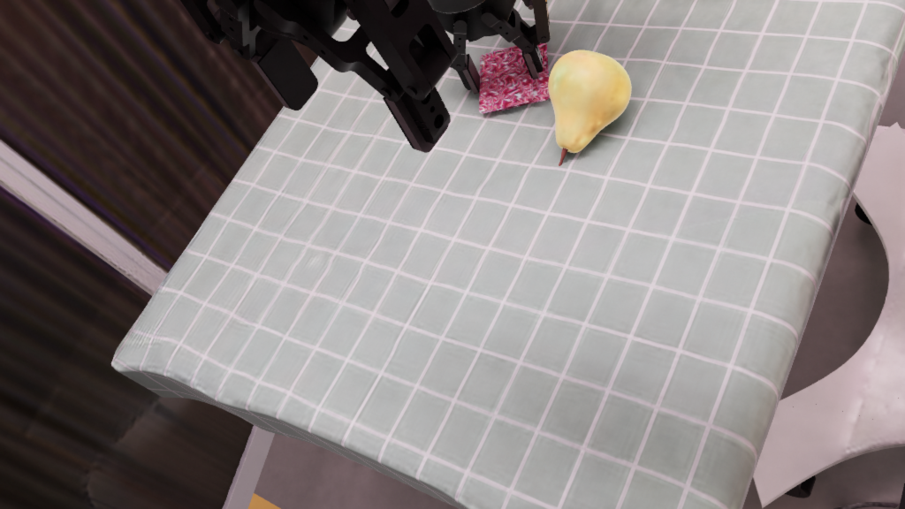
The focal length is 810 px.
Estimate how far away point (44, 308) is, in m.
0.928
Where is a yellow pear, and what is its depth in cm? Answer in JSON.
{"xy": [578, 91], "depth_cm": 70.3}
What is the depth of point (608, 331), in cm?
63.0
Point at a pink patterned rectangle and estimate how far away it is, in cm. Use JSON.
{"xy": [503, 77], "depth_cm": 82.6}
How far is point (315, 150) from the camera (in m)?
0.877
